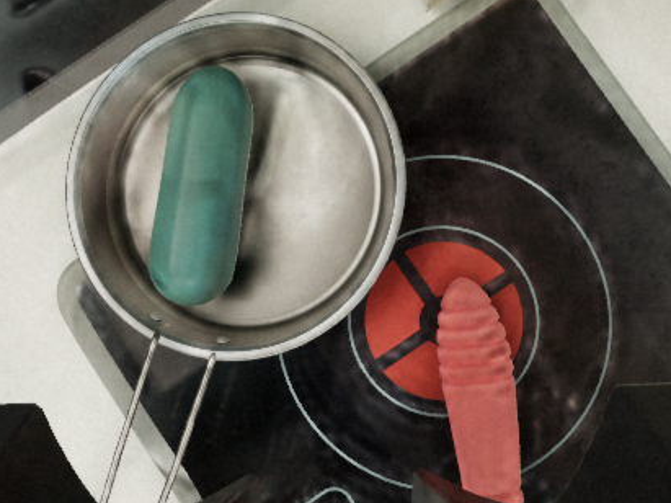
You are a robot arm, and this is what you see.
**Question:** If you want to line up with the red handled fork at (472, 332), is it a left or a right move?
**Answer:** right

**Question:** Does aligning the hand with point (626, 128) involve moving right? Yes or no?
**Answer:** yes

**Question:** Seen from my wrist camera, is point (240, 43) above or below my line, and how far, in cm? A rough figure will do.
**Answer:** up by 9 cm

**Question:** Guess how far the red handled fork at (472, 332) is from the lens. [cm] A rough figure will do.
**Answer:** ~18 cm

**Question:** If we only count the gripper's forward direction, how far is point (240, 43) from the fingertips, in cm? A rough figure will do.
**Answer:** ~9 cm

